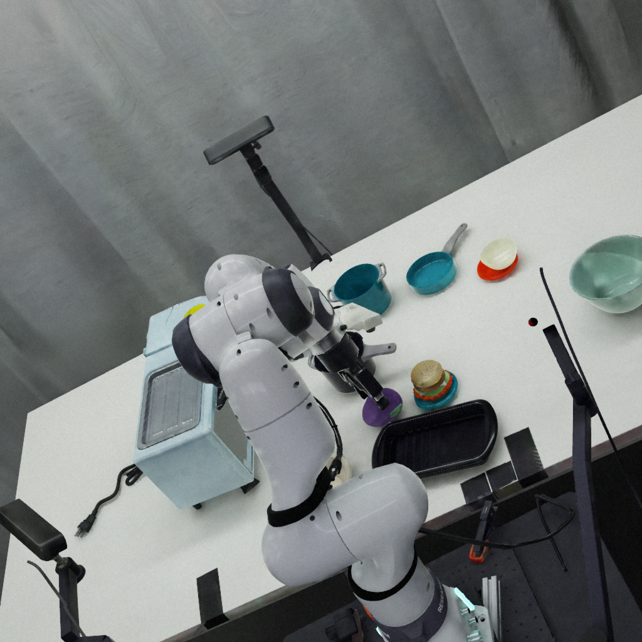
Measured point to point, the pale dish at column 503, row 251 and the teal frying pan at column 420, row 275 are 0.2 m apart.
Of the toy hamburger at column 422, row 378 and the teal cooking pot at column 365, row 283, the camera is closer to the toy hamburger.
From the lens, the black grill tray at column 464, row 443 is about 2.0 m away.
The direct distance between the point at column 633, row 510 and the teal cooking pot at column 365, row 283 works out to 0.9 m.
